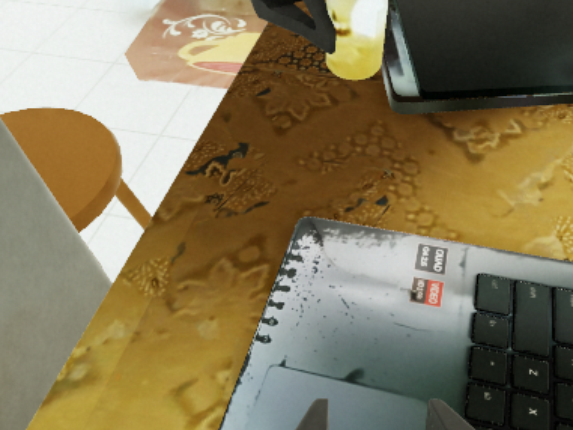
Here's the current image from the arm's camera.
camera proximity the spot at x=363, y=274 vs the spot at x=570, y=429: the spot at x=570, y=429
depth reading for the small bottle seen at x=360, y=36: 26.8 centimeters
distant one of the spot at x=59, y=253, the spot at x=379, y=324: the spot at x=59, y=253
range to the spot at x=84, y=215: 72.1 centimeters
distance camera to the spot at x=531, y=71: 33.2 centimeters
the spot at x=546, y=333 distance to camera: 21.7 centimeters
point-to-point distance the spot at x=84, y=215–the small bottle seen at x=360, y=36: 55.8 centimeters
